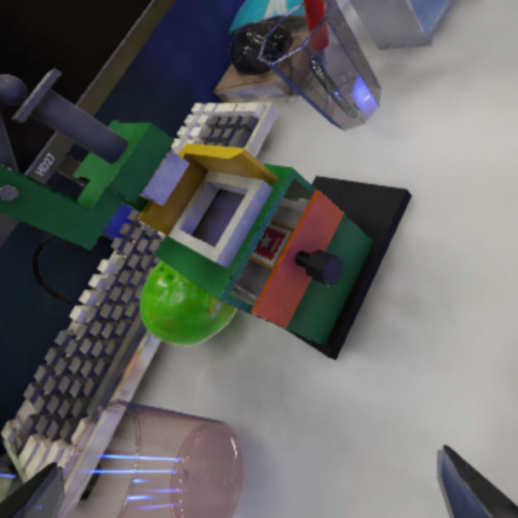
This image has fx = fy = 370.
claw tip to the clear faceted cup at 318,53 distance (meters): 0.28
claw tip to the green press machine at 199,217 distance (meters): 0.17
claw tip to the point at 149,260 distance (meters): 0.34
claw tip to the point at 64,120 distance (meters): 0.15
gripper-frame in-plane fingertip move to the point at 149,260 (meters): 0.14 left and 0.05 down
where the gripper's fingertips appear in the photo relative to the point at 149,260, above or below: below
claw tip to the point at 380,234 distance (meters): 0.20
